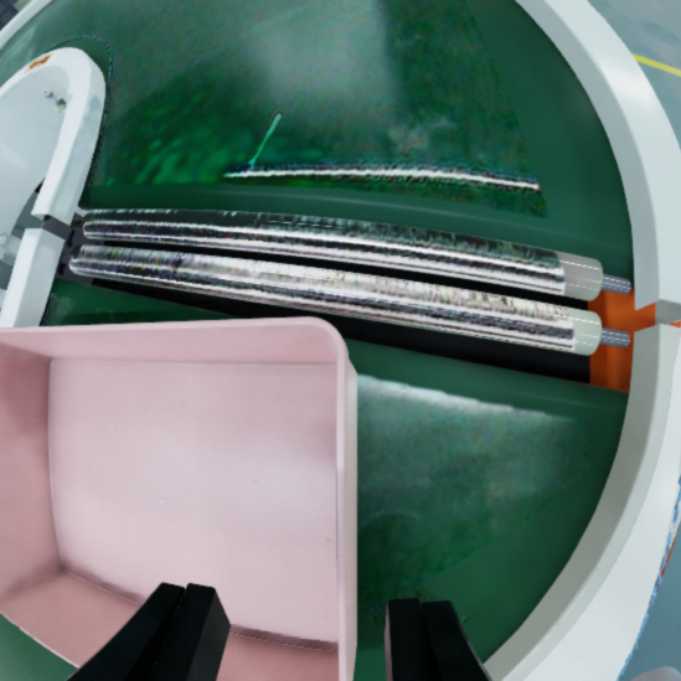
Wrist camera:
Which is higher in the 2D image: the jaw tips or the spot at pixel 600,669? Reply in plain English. The jaw tips are higher in the 2D image.
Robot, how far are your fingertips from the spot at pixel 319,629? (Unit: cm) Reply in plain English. The distance separating the spot at pixel 319,629 from the fingertips is 19.3cm.
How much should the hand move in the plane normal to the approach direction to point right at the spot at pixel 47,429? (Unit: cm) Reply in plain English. The in-plane displacement from the gripper axis to the spot at pixel 47,429 amounts to 27.5cm to the left and 7.6cm down.
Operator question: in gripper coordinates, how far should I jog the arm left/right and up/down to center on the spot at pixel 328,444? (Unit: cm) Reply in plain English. In the end effector's frame, pointing the fingers straight at the spot at pixel 328,444 calls for a shift of 0.6cm to the left and 4.7cm down.
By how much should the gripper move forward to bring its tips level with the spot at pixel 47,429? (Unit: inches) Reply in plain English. The spot at pixel 47,429 lies ahead of the gripper tips, along the gripper axis, by 6.6in.
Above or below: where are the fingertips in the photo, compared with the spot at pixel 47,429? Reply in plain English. The fingertips appear below the spot at pixel 47,429 in the photo.
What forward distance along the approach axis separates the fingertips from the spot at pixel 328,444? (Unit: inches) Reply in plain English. Only counting the approach direction, the spot at pixel 328,444 is forward of the fingertip plane by 5.7in.
